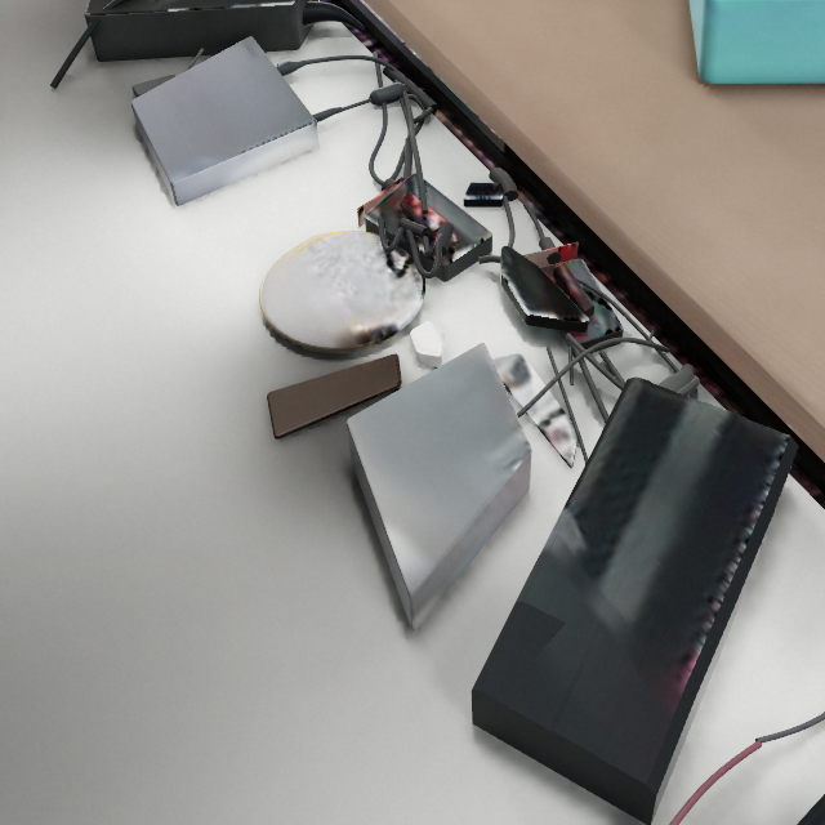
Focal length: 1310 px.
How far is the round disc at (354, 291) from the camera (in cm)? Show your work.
Physical size ≈ 13.5 cm
Endpoints: (259, 291), (425, 291)
Size in the image = 425 - 259 = 166 px
Distance = focal length * physical size / size in the image = 1310 * 13.5 / 166 = 106.5 cm
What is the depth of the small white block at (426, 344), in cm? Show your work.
Physical size ≈ 2.7 cm
Endpoints: (409, 344), (444, 344)
Size in the image = 444 - 409 = 35 px
Distance = focal length * physical size / size in the image = 1310 * 2.7 / 35 = 101.1 cm
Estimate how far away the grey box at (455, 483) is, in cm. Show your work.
Physical size ≈ 12.1 cm
Endpoints: (372, 520), (532, 449)
Size in the image = sqrt((532 - 372)^2 + (520 - 449)^2) = 175 px
Distance = focal length * physical size / size in the image = 1310 * 12.1 / 175 = 90.6 cm
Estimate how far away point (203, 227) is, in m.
1.14
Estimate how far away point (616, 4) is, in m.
1.28
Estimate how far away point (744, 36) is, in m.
1.15
